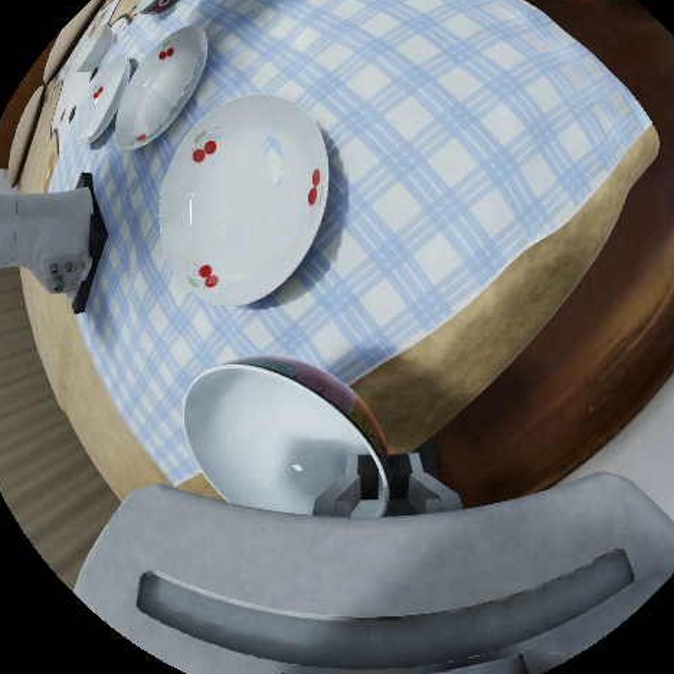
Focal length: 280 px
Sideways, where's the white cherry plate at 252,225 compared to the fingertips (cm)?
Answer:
Left: 10.8 centimeters
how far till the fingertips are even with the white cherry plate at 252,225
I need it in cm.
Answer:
Around 12.8 centimeters
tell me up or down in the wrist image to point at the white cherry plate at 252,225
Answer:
Up
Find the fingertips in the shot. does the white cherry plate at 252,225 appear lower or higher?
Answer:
Higher
